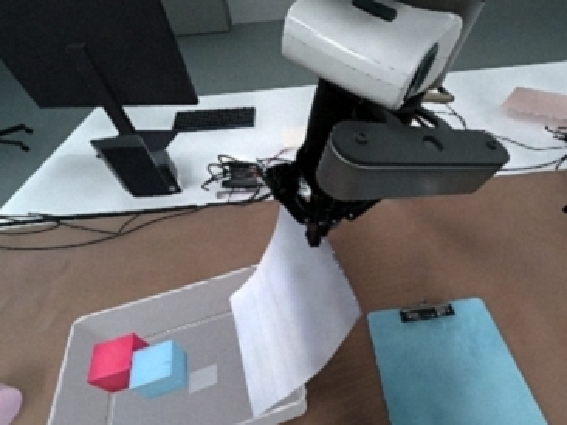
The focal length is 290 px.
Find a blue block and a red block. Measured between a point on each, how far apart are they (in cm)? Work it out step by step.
Blue block: at (146, 374), depth: about 44.3 cm
Red block: at (101, 373), depth: about 44.6 cm
Offset across the image: about 7.1 cm
Depth offset = 44.6 - 44.3 = 0.3 cm
Straight-line distance = sqrt(offset across the image^2 + depth offset^2) = sqrt(7.1^2 + 0.3^2) = 7.1 cm
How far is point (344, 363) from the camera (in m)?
0.500
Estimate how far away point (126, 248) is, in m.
0.701
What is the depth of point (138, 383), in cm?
43.5
